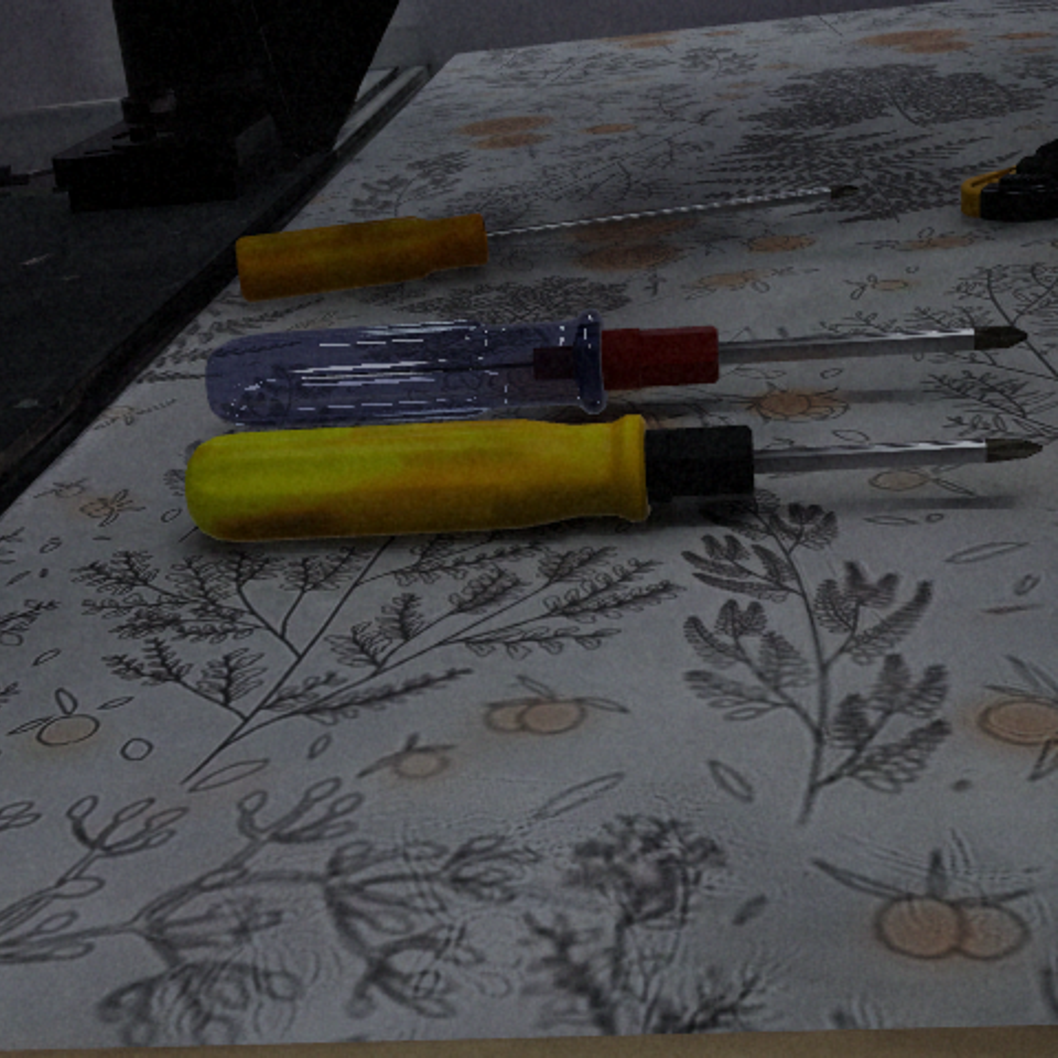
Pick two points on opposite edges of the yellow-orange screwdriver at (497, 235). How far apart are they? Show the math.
True size ≈ 17.0 cm
Edge pixels: (238, 271), (853, 187)
Size in the image = √((853 − 238)² + (271 − 187)²) = 621 px
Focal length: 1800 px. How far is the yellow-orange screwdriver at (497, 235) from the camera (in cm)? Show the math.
Distance = focal length × true size / size in the image = 1800 × 17.0 / 621 = 49.3 cm
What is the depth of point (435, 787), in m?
0.232
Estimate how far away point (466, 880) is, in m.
0.210
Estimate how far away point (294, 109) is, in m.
0.458
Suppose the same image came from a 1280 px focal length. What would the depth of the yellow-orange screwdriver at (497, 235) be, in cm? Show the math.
Distance = focal length × true size / size in the image = 1280 × 17.0 / 621 = 35.0 cm
